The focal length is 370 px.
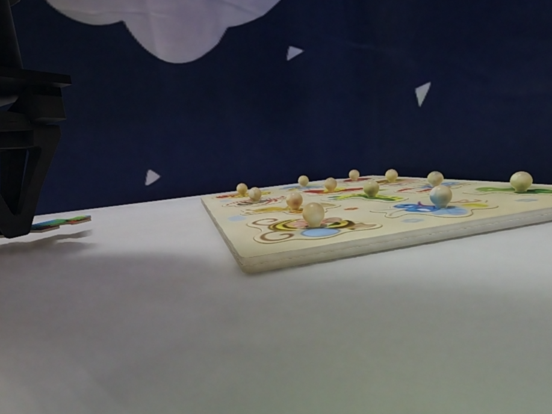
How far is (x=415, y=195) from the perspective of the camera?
0.893 ft

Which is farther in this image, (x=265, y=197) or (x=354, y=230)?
(x=265, y=197)

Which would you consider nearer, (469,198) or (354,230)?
(354,230)

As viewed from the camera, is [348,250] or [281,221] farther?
[281,221]

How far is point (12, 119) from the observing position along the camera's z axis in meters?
0.232

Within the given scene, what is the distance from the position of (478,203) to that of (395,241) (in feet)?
0.271

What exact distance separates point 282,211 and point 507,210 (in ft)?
0.432

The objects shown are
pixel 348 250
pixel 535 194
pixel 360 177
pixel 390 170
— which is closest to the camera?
pixel 348 250

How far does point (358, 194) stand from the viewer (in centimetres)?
31.0

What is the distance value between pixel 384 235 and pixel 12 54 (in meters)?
0.254

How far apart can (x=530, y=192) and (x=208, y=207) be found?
0.237 metres

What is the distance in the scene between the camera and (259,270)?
0.493ft

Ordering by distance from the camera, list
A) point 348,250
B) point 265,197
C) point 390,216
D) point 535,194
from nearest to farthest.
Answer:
point 348,250, point 390,216, point 535,194, point 265,197

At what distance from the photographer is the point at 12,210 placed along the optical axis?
26.1 centimetres

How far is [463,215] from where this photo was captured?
185 mm

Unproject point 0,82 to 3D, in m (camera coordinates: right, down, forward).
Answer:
(-0.164, -0.074, 0.220)

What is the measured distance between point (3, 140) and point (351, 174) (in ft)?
1.079

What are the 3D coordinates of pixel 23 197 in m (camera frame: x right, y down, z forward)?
(-0.172, -0.006, 0.251)

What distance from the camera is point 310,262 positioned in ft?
0.511

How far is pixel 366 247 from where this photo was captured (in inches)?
6.37

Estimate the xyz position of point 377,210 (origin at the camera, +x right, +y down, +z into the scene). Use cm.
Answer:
(6.2, 0.2, 22.5)

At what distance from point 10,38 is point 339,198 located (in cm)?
24.9

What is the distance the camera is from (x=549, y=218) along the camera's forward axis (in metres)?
0.186
